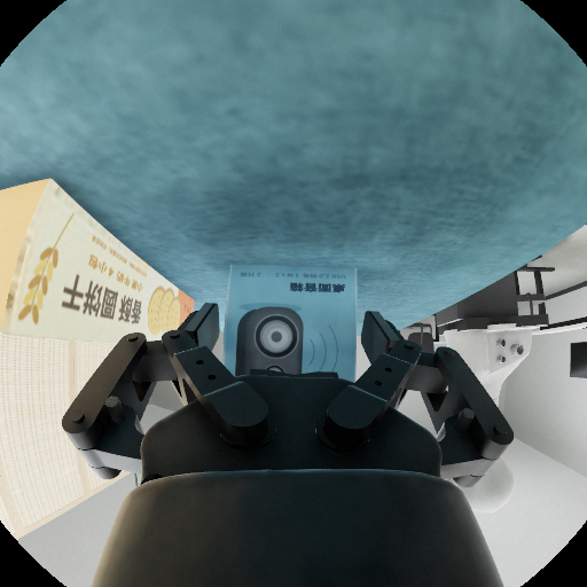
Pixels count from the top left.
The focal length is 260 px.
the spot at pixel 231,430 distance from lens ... 5.2 cm
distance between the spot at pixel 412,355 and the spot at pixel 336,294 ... 5.3 cm
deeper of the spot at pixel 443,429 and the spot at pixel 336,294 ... the spot at pixel 336,294
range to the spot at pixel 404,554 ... 1.4 cm
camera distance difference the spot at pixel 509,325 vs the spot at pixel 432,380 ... 24.2 cm
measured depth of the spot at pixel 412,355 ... 9.5 cm
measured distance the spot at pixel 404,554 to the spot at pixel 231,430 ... 4.6 cm
